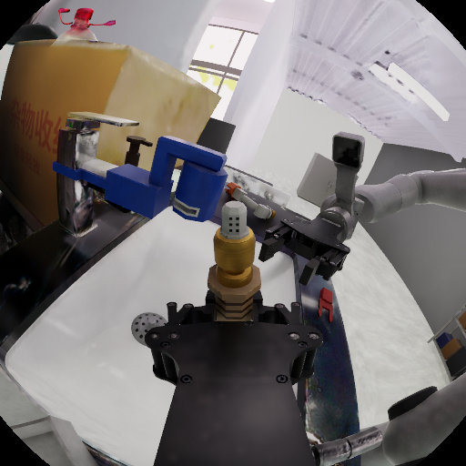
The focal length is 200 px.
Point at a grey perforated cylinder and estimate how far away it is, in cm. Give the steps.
Position in the image: (234, 216)
Endpoints: (234, 201), (234, 239)
Size in the image = 239 - 201 = 38 px
Actual size ≈ 2.0 cm
Depth = focal length · actual size / size in the image = 200 · 2.0 / 38 = 10.5 cm
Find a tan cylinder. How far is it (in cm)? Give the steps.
Position in the image: (238, 285)
Endpoints: (208, 274), (260, 274)
Size in the image = 260 - 208 = 52 px
Actual size ≈ 3.4 cm
Depth = focal length · actual size / size in the image = 200 · 3.4 / 52 = 13.1 cm
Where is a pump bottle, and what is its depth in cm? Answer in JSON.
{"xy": [134, 155], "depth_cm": 30.2}
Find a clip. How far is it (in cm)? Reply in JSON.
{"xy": [327, 299], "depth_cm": 30.6}
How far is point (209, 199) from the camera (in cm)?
19.2
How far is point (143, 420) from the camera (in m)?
0.162
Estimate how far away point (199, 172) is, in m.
0.174
